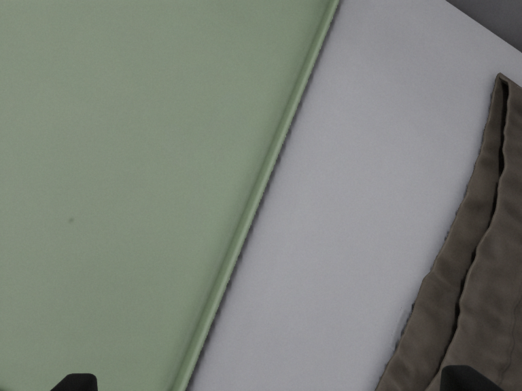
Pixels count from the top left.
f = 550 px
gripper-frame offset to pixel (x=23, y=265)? 4.3 inches left, 1.2 inches down, 5.9 inches forward
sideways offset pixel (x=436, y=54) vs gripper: 5.7 inches right
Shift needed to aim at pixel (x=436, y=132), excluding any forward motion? 5.4 inches right, 0.4 inches up
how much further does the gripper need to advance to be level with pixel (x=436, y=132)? 11.6 inches
